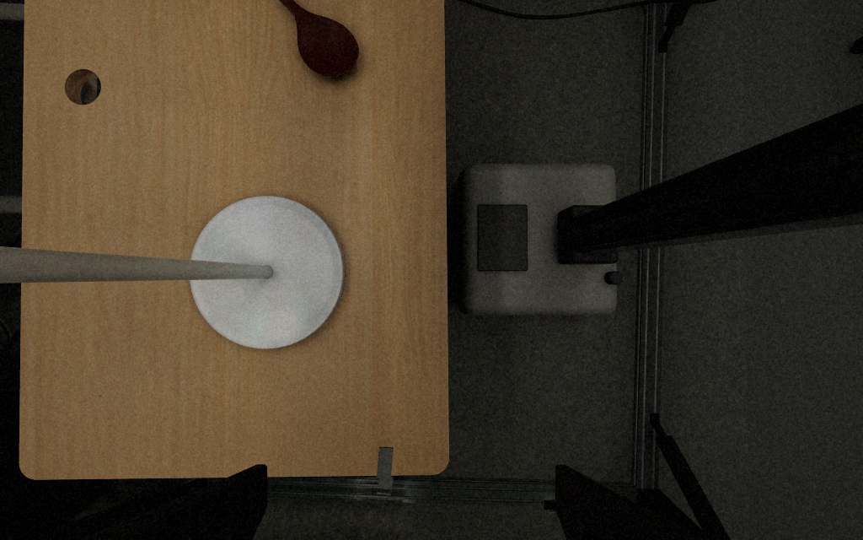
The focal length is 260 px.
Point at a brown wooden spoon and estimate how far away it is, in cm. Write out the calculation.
Location: (315, 35)
Endpoints: (303, 59), (324, 16)
Span in the image = sqrt((324 - 303)^2 + (59 - 16)^2) = 48 px
Physical span ≈ 6.7 cm
Depth = focal length * physical span / span in the image = 260 * 6.7 / 48 = 36.3 cm
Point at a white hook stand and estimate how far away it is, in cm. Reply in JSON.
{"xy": [244, 281], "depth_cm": 35.9}
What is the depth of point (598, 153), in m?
1.000
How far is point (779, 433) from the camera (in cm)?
98.8
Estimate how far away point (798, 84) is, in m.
1.007
